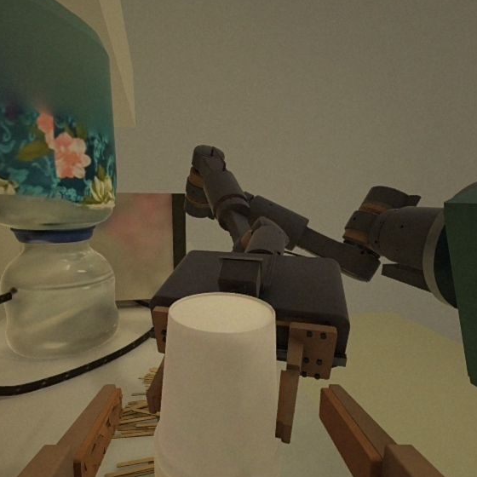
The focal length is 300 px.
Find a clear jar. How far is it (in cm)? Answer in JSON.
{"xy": [46, 286], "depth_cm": 58.5}
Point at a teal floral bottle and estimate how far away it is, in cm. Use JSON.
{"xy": [14, 136], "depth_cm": 50.4}
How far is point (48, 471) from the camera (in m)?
0.066
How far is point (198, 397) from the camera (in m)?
0.125
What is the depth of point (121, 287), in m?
0.898
